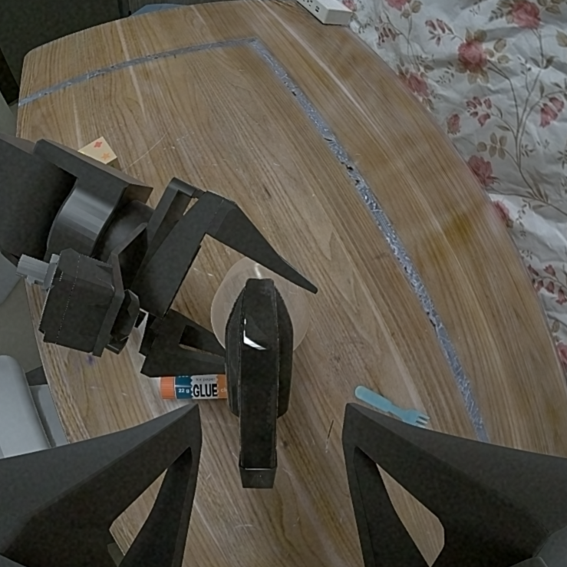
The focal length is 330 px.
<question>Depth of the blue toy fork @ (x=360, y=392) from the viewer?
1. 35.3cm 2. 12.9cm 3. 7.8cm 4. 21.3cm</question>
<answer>1. 35.3cm</answer>
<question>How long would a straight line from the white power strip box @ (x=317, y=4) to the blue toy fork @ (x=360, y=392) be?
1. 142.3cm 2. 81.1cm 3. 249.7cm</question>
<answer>2. 81.1cm</answer>
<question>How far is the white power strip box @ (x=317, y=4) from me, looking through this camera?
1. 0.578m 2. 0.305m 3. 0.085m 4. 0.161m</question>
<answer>1. 0.578m</answer>
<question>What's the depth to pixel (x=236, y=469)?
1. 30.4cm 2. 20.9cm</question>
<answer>1. 30.4cm</answer>
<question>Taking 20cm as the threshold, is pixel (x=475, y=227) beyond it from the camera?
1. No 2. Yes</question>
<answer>2. Yes</answer>
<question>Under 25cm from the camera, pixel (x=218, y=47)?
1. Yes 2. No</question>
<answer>2. No</answer>
